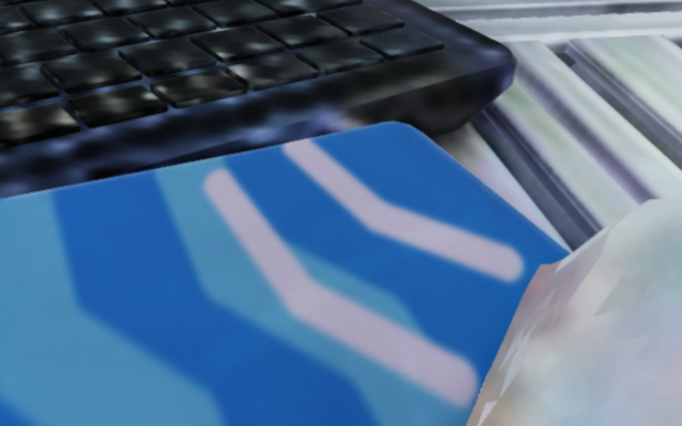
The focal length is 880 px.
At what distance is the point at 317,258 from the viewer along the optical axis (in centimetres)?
10.2

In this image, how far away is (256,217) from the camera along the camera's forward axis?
10.8cm

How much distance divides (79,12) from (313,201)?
0.113m

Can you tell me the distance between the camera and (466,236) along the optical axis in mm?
109

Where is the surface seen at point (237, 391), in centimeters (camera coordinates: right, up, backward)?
(-1.0, -1.7, -8.4)

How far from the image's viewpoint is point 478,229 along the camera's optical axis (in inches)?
4.33

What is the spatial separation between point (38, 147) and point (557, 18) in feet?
0.600

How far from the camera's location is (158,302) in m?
0.093

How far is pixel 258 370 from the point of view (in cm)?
8.6

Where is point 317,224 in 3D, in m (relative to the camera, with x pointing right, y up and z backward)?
(-0.003, -0.001, -0.108)

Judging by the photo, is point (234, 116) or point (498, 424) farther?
point (234, 116)

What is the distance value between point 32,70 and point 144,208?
7.7cm

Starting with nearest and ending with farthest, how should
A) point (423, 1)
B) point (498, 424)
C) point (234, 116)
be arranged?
point (498, 424) < point (234, 116) < point (423, 1)

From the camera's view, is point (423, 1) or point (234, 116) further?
point (423, 1)

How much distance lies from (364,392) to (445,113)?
112 millimetres

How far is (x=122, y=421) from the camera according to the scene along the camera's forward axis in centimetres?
7.9

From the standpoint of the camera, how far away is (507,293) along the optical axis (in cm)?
10.0

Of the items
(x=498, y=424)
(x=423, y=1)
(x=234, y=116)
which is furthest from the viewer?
(x=423, y=1)

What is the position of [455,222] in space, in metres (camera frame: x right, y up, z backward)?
(0.014, -0.001, -0.111)

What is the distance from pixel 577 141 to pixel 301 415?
15.1 centimetres

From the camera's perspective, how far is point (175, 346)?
0.088 metres

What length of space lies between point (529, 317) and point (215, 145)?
0.291 feet
